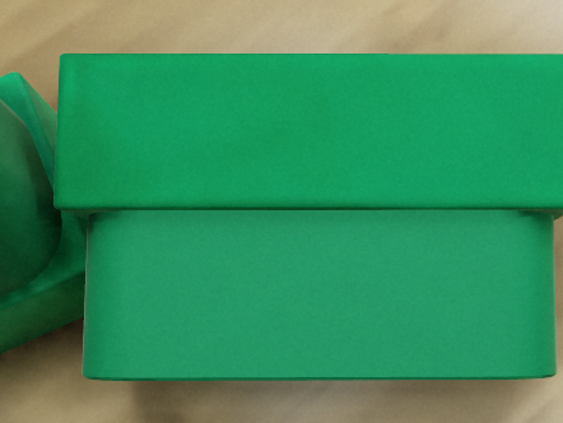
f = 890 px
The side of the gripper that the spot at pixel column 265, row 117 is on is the left.
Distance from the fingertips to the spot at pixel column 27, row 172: 0.053 meters.
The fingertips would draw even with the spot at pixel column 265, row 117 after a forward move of 0.011 meters.
